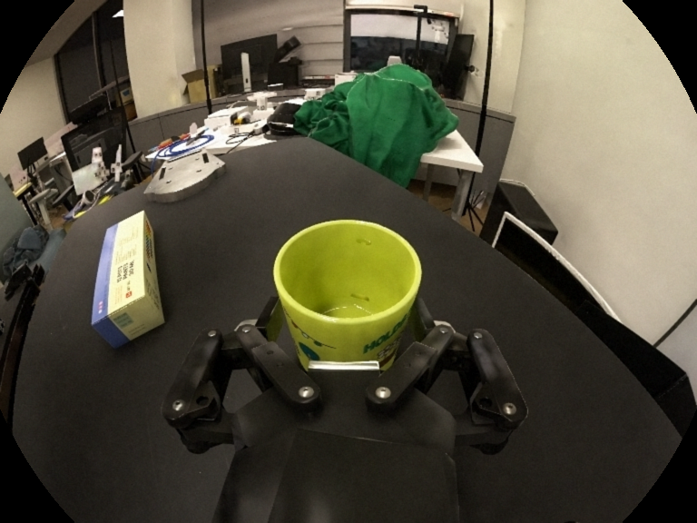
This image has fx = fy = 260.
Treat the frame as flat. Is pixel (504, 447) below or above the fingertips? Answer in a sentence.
In the frame, pixel (504, 447) is below the fingertips.

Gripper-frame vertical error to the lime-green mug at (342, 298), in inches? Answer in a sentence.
For the arm to point straight at the lime-green mug at (342, 298), its up/down shift in the gripper frame is 1 inch down.

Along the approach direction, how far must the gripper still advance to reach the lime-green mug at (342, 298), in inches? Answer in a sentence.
The forward offset of the lime-green mug at (342, 298) from the gripper's fingertips along the tool axis is 2 inches.

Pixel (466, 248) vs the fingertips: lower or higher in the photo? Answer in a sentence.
Pixel (466, 248) is higher in the photo.

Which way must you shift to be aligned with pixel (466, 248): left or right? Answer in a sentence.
Relative to the gripper, pixel (466, 248) is on the right.

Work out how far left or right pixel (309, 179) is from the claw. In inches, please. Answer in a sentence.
The sideways correction needed to align the end effector with pixel (309, 179) is 3 inches to the left.

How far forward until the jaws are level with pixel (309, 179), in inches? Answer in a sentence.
Along the gripper's pointing direction, pixel (309, 179) lies ahead of the fingertips by 12 inches.

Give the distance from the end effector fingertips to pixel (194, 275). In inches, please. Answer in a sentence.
The distance from the fingertips to pixel (194, 275) is 8 inches.

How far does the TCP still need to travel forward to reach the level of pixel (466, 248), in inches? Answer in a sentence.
The remaining forward travel before the fingers are even with pixel (466, 248) is 5 inches.

